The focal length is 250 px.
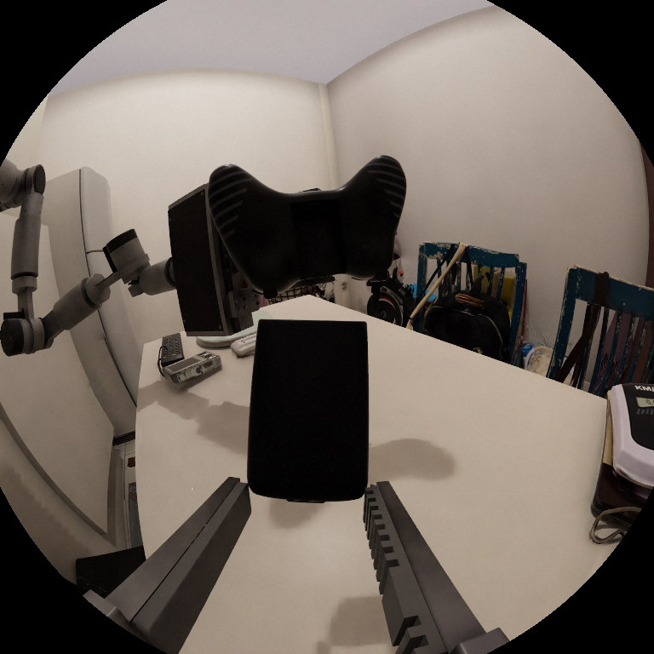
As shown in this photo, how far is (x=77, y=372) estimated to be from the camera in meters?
0.80

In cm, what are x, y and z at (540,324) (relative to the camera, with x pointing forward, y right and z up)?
(125.9, 143.6, 2.0)

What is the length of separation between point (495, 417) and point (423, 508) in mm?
146

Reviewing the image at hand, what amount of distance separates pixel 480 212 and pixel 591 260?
2.752ft

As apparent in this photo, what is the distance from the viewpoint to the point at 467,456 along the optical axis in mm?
195

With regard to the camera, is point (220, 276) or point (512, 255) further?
point (512, 255)

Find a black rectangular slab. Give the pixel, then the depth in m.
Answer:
[330, 435], 0.063 m

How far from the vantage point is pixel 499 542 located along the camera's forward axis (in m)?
0.10

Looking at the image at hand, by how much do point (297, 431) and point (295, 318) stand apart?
0.55 meters

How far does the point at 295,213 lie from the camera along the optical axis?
0.613 ft

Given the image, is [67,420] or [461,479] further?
[67,420]

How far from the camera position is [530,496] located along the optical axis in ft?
0.43

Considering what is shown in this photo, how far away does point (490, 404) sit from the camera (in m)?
0.25

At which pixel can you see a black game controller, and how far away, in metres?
[286, 250], 0.172 metres

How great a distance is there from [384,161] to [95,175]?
168.6 centimetres

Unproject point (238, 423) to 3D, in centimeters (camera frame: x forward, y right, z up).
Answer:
(27.6, -10.8, -11.7)

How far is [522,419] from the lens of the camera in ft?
0.71

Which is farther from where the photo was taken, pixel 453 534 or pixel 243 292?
pixel 243 292

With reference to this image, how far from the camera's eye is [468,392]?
283 mm
